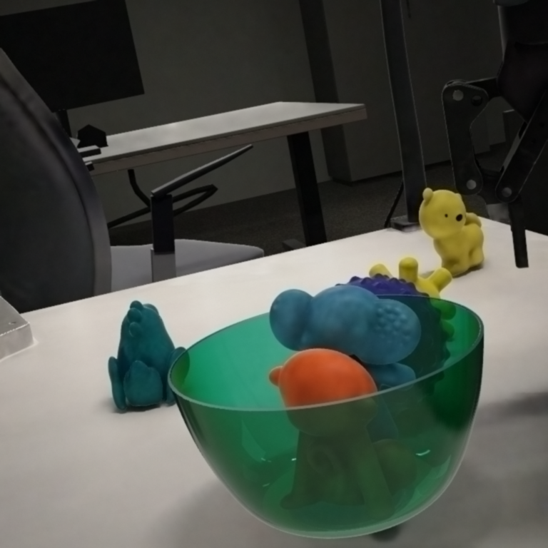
Measured point to point, the yellow toy near (438,213) and pixel (389,61) are 10.6 inches apart.
Relative to the camera, the dark teal toy near (138,375) sits at a depth of 24.7 inches.
The yellow toy near (438,213) sits 31.2 inches from the camera.
Along the camera's viewing axis, pixel (521,168) is 18.8 inches out.
The image puts pixel (397,537) at a depth of 16.4 inches.
Subtracting the depth of pixel (389,61) from that of pixel (536,217) gives 41.0 inches.
Looking at pixel (387,338) and pixel (16,340), the one further back is pixel (16,340).
Pixel (499,189) appears at a camera distance of 19.1 inches.
